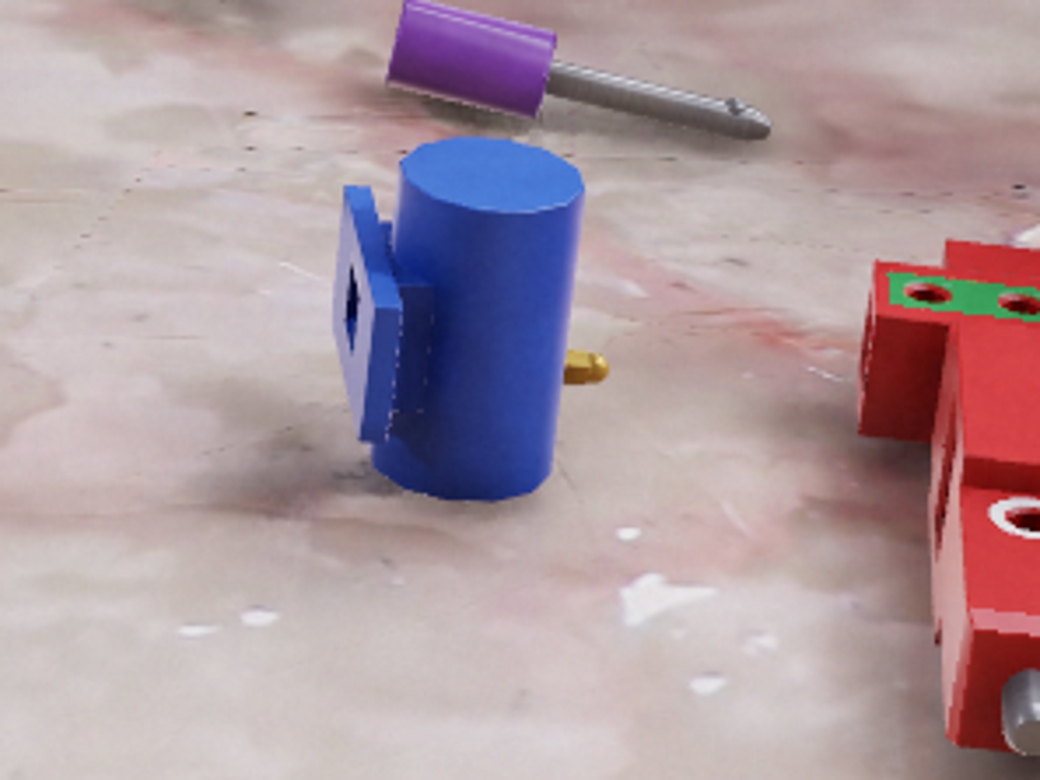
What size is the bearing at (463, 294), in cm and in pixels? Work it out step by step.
Actual size ~ 5.2 cm
Edge pixels: (442, 140), (492, 503)
Size in the image = sqrt((492 - 442)**2 + (503 - 140)**2) = 366 px
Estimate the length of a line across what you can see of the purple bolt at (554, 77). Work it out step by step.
Actual size ~ 6.4 cm
Edge pixels: (396, 40), (770, 129)
Size in the image = sqrt((770 - 396)**2 + (129 - 40)**2) = 384 px
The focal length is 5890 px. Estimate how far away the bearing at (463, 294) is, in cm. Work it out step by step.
Depth = focal length * actual size / size in the image = 5890 * 5.2 / 366 = 83.7 cm
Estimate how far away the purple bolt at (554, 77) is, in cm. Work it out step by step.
Depth = focal length * actual size / size in the image = 5890 * 6.4 / 384 = 98.2 cm
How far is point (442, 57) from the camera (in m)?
0.97
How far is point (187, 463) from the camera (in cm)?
84.4
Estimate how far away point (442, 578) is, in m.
0.82
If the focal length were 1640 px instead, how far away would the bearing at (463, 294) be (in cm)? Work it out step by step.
Depth = focal length * actual size / size in the image = 1640 * 5.2 / 366 = 23.3 cm
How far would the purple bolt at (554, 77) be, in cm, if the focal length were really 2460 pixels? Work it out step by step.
Depth = focal length * actual size / size in the image = 2460 * 6.4 / 384 = 41.0 cm
